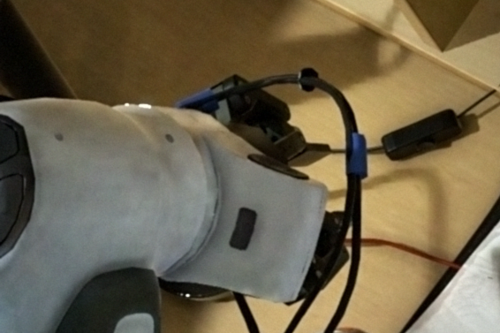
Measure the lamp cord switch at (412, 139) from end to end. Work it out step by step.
True size ≈ 5.9 cm
Opposite edges: (384, 151), (459, 120)
Apparent size = √((459 - 384)² + (151 - 120)²) = 81 px
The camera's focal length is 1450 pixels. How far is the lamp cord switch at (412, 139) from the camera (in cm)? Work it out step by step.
Depth = focal length · true size / apparent size = 1450 · 5.9 / 81 = 105.6 cm
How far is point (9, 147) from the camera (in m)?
0.612
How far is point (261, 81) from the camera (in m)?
0.817
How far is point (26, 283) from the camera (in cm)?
62.1
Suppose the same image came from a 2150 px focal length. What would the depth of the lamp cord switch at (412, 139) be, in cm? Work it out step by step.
Depth = focal length · true size / apparent size = 2150 · 5.9 / 81 = 156.6 cm
